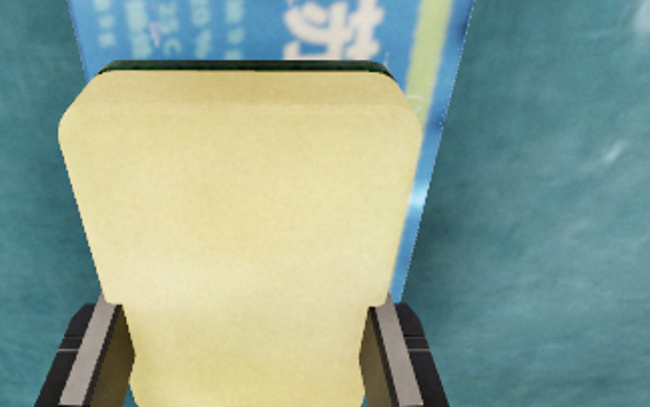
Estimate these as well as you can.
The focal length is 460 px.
<question>Tell me by how much the surface at x=542, y=371 is farther from the camera than the yellow sponge seen at x=185, y=195.
A: 15.2 cm B: 9.0 cm C: 25.9 cm</question>
<answer>C</answer>
<question>Tell me by how much the surface at x=560, y=399 is farther from the camera than the surface at x=638, y=197.
A: 5.7 cm B: 11.8 cm</question>
<answer>B</answer>
<question>Tell me by how much the surface at x=3, y=213 is farther from the camera than the surface at x=354, y=165.
A: 13.4 cm B: 7.4 cm</question>
<answer>A</answer>
<question>Tell me by how much the surface at x=626, y=225 is farther from the camera than the surface at x=97, y=253.
A: 36.4 cm B: 77.8 cm C: 166.7 cm D: 17.0 cm</question>
<answer>D</answer>
<question>How far would I have to move to get from the surface at x=97, y=253 to the yellow sponge seen at x=185, y=195 in a straight line?
A: 2.8 cm B: 5.3 cm</question>
<answer>A</answer>
